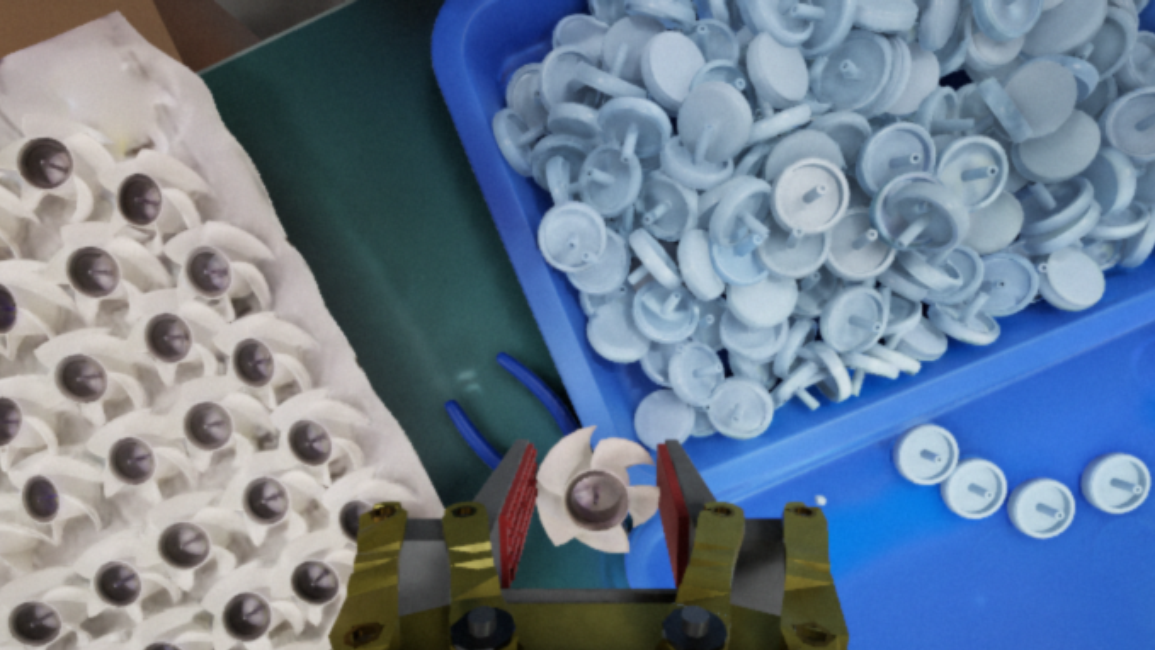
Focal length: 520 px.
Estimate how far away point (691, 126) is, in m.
0.222
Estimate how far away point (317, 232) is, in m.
0.274
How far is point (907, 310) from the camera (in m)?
0.254
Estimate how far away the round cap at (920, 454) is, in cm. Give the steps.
True span: about 3.3 cm
Endpoints: (893, 454), (957, 454)
Span in pixels = 957 - 893 = 64 px
Distance = focal length * true span / span in pixels = 520 * 3.3 / 64 = 26.8 cm
